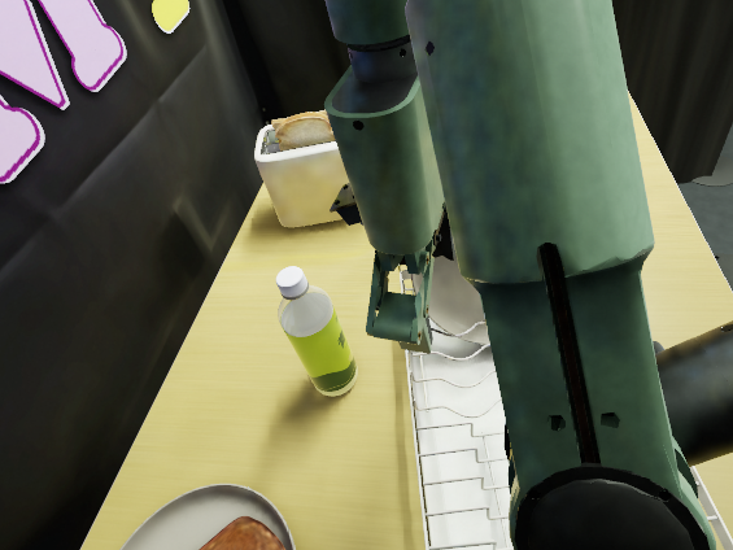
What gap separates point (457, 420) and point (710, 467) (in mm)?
267

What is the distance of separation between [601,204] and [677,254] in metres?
0.68

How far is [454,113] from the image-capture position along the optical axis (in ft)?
0.43

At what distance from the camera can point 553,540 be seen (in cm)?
16.5

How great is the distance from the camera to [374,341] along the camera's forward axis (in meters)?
0.68

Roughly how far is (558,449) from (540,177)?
0.10 metres

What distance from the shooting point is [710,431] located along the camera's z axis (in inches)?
7.11

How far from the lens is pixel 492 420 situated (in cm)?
56.0

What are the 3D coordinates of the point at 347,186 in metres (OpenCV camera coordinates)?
(-0.012, -0.063, 0.315)

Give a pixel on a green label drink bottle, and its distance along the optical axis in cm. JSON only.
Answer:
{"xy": [308, 319], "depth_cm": 52.0}

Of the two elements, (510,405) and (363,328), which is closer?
(510,405)

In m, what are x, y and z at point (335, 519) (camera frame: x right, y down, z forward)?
(-0.031, 0.264, 0.544)

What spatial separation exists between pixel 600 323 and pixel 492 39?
0.09 m

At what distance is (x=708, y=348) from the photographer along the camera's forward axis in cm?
18.7

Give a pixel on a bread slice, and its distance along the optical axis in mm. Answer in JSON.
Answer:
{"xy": [314, 131], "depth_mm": 747}

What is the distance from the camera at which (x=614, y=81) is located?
121 mm

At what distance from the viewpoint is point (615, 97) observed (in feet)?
0.40

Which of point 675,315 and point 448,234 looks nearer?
point 448,234

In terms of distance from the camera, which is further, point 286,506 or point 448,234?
point 286,506
